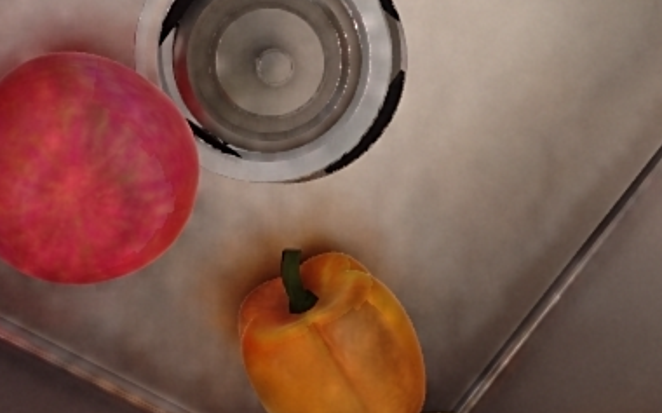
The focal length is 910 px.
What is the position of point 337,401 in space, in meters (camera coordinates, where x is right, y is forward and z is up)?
(0.003, 0.381, -0.082)

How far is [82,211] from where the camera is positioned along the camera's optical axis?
33.3 centimetres

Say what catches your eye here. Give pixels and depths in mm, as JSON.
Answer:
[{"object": "orange bell pepper", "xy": [364, 352], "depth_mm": 379}, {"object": "sink strainer", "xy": [270, 65], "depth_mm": 398}, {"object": "red fruit", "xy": [112, 148], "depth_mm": 332}]

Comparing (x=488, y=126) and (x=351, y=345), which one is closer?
(x=351, y=345)

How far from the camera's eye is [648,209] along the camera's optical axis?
1.476 feet

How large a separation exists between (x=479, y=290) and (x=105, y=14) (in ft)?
0.71

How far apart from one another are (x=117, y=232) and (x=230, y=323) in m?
0.11

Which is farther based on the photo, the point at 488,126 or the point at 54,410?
the point at 488,126

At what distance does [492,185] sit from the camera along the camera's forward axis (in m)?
0.45

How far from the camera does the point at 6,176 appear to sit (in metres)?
0.33

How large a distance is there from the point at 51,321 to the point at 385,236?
0.507 ft

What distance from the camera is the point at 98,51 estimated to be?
0.39 meters

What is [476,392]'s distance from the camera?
1.563 feet

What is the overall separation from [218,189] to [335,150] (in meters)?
0.06

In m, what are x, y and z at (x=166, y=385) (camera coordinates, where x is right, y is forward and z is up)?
(-0.077, 0.440, -0.085)

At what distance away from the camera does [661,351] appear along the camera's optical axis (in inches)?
15.31

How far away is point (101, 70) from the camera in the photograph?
349 mm

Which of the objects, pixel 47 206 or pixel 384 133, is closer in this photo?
pixel 47 206
